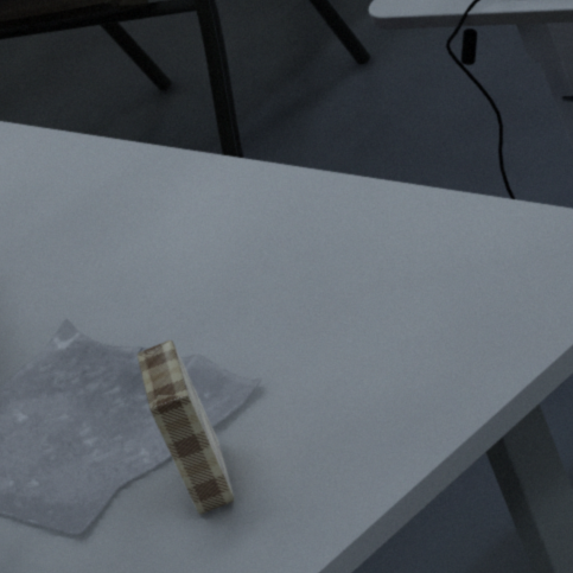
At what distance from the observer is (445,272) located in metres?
2.91

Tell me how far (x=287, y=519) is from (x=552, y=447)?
1.076ft

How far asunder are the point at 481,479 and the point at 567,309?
1.37 metres

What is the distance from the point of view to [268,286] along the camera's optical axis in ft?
9.86

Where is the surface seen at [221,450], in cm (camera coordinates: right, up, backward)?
(-5.2, -13.1, -279.3)

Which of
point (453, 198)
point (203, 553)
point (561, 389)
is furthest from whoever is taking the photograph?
point (561, 389)

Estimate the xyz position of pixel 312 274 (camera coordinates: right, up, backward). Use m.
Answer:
(0.022, 0.010, -2.994)

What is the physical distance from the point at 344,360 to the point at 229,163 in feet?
1.46

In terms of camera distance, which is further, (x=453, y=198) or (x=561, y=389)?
(x=561, y=389)

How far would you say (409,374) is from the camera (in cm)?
279.0

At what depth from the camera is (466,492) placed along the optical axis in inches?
162.60

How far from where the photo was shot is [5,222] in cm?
330.8

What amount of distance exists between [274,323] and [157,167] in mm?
392

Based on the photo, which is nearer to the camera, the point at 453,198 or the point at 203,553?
the point at 203,553

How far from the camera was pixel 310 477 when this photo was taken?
2708mm

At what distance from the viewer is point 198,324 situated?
299.1cm

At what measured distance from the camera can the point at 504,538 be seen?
4.02m

